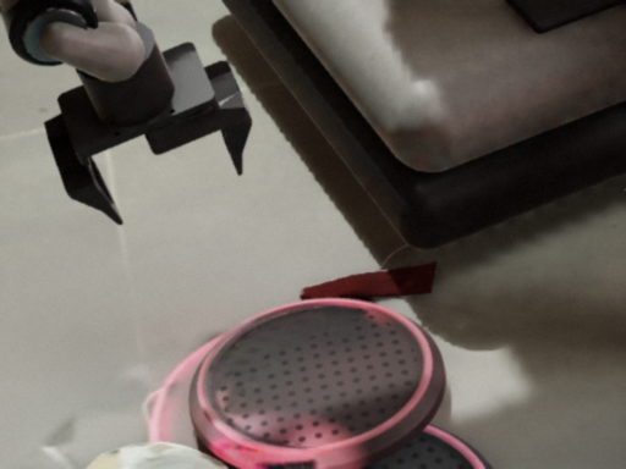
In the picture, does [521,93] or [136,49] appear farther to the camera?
[521,93]

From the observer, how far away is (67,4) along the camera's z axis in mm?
1286

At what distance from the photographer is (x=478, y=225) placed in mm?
1666

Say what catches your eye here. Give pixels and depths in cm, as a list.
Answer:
- pink-rimmed grey disc (247, 403): 160.0 cm
- dark red flat strip (358, 287): 171.6 cm

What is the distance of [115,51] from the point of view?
131.4 centimetres

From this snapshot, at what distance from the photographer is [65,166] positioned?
1.394 meters

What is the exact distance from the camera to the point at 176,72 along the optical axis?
1.392m

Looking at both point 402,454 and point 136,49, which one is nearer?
point 136,49

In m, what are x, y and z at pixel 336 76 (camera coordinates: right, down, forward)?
(0.020, -0.132, 1.696)

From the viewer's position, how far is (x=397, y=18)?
5.456 ft

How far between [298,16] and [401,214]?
0.211 m

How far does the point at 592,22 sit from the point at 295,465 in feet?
1.413

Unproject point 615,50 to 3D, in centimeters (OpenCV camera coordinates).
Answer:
(24.3, -14.8, 163.2)

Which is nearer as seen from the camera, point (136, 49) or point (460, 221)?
point (136, 49)

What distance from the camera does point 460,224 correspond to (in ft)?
5.431

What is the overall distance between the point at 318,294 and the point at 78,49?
19.07 inches

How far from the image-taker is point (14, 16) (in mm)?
1284

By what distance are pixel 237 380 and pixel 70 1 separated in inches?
17.35
